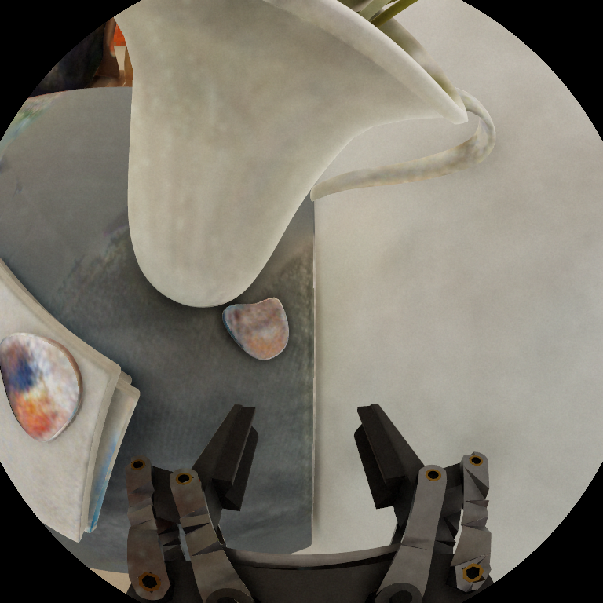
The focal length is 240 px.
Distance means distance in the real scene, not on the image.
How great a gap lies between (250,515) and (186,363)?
185mm

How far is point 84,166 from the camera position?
134 millimetres

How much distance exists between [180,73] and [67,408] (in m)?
0.140

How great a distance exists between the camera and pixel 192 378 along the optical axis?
0.581 feet

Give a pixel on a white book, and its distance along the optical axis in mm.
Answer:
(94, 411), 78 mm

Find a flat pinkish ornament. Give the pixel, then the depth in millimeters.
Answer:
[267,330], 212 millimeters

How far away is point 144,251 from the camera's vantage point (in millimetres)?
108

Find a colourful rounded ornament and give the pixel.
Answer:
(52, 373)

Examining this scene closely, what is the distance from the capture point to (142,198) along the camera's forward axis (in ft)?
0.225

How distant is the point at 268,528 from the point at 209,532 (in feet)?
0.818

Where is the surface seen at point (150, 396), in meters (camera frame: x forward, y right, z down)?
(0.157, -0.126, 0.079)

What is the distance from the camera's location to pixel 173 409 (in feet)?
0.540

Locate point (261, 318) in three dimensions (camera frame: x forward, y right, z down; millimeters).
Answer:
(211, -37, 15)

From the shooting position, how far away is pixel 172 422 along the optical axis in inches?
6.38

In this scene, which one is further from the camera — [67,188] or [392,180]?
[67,188]

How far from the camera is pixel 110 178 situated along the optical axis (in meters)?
0.150

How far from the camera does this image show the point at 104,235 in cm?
14.9

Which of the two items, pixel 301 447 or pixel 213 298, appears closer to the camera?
pixel 213 298

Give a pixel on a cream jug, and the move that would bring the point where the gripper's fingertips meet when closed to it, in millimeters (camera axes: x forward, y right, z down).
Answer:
(247, 67), offset (-102, -10, -100)

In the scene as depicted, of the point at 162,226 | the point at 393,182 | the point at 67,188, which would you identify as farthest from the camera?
the point at 67,188

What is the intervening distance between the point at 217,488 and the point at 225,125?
11.0 cm
